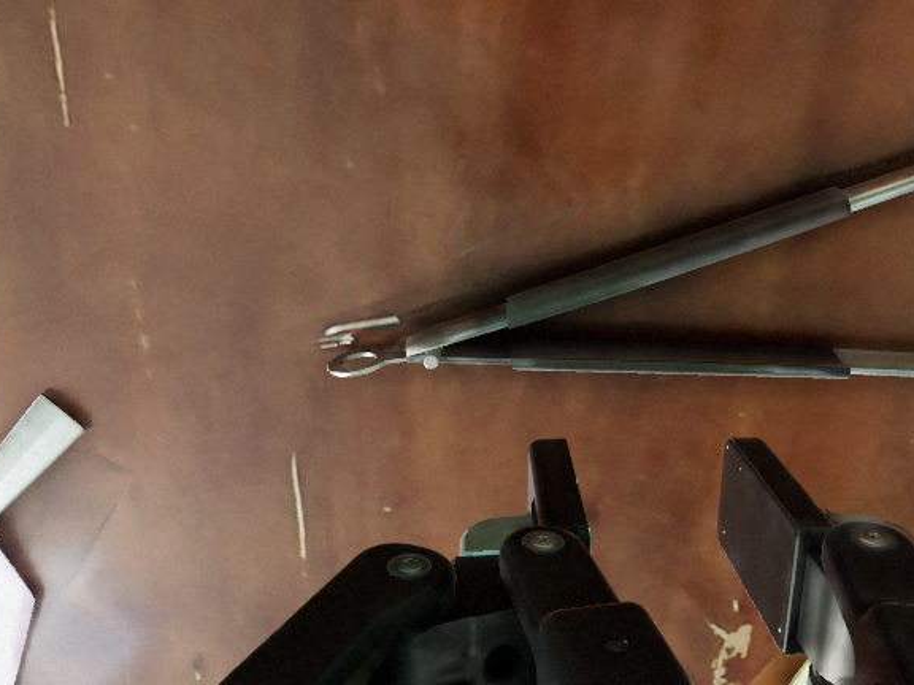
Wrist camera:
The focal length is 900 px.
the spot at <356, 54> position wrt fingertips (mm; use signs: + is right and down and forward) = (-68, -79, 149)
fingertip-to-spot at <357, 167> displacement (mm; positive means right and down and forward) = (-69, -43, 152)
gripper tip distance to the spot at <514, 468> (mm) = 173
